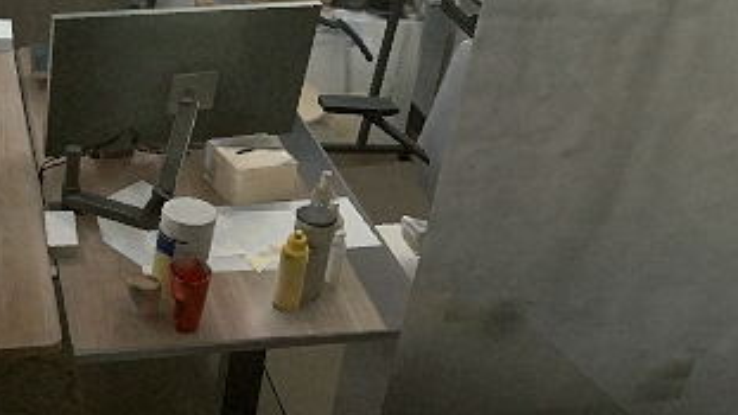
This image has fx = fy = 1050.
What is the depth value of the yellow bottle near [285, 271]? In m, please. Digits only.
2.11
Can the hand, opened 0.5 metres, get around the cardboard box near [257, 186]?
Yes.
